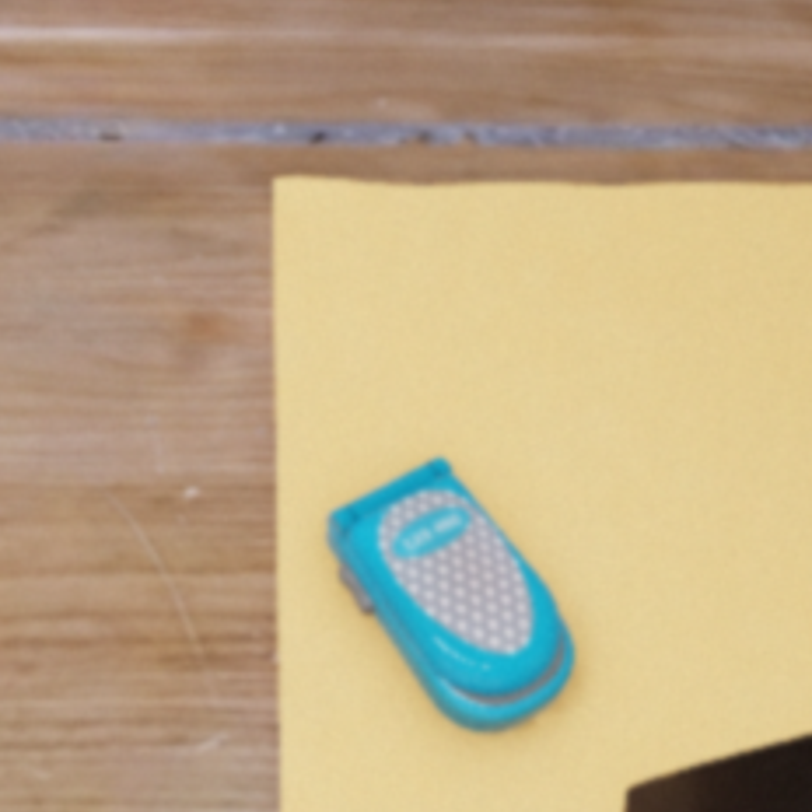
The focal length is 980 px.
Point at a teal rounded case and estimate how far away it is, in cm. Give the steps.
Location: (491, 614)
Opposite edges: (371, 492), (542, 711)
Size in pixels = sqrt((542 - 371)^2 + (711 - 492)^2) = 278 px
Real size ≈ 8.9 cm
Distance = focal length * real size / size in pixels = 980 * 8.9 / 278 = 31.4 cm
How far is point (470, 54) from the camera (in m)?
0.59
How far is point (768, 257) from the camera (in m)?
0.47
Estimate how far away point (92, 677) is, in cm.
33.4
